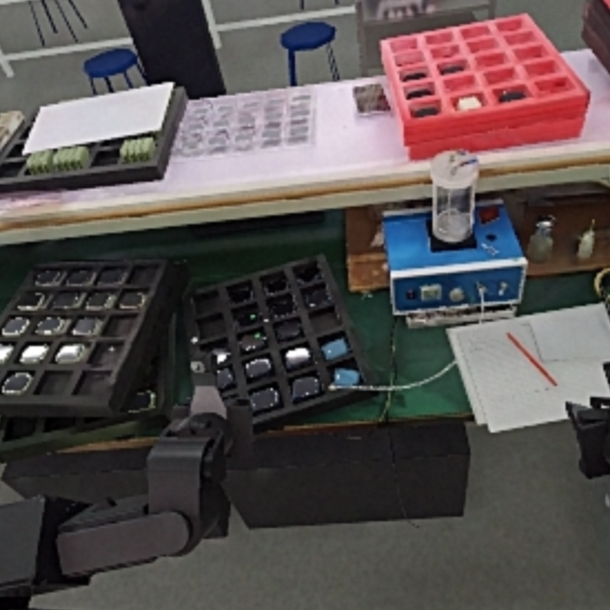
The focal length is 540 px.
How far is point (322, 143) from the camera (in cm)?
111.5
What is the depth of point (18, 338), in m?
1.017
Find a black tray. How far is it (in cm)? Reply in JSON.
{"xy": [214, 305], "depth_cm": 115.1}
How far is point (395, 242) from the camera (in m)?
1.035
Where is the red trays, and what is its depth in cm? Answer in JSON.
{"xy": [520, 65], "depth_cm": 106.8}
